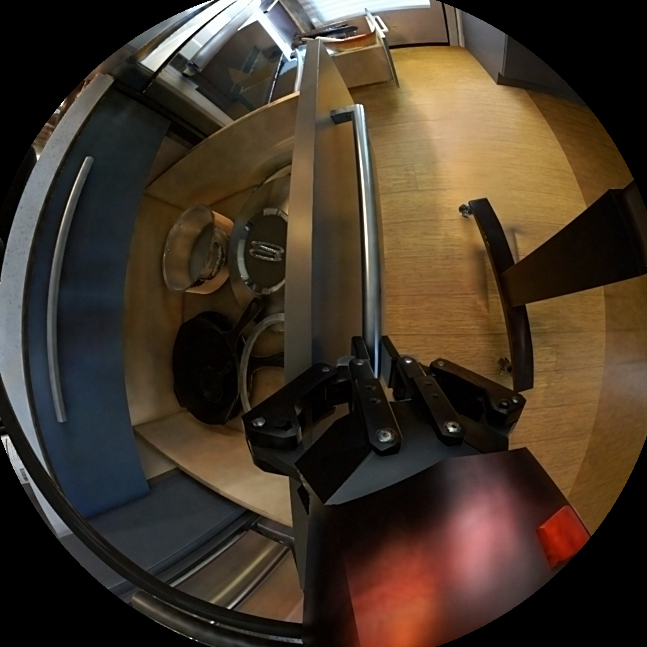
Straight-line distance, the large cast iron skillet at column 189, row 346 to the spot at column 171, row 160: 46.5 centimeters.
The vector from the pale grey ring at column 244, row 399 to the drawer at column 96, row 465 has a length of 31.8 centimeters.
Comparing how far the large cast iron skillet at column 189, row 346 and the spot at column 334, row 201 are from the camera, the farther is the large cast iron skillet at column 189, row 346.
In terms of distance to the camera, between the spot at column 313, row 205 and the drawer at column 96, row 465 the larger belongs to the drawer at column 96, row 465.
Going straight from the spot at column 362, row 225 to the oven door at column 241, row 72 covers 60.7 centimeters.
From the lens, the pale grey ring at column 244, row 399 is about 44.7 centimeters away.
The estimated distance from the spot at column 143, row 323 to the spot at column 334, row 201 is 55.6 centimeters.
Seen from the camera, the spot at column 339, row 201 lies at a depth of 18.4 centimeters.
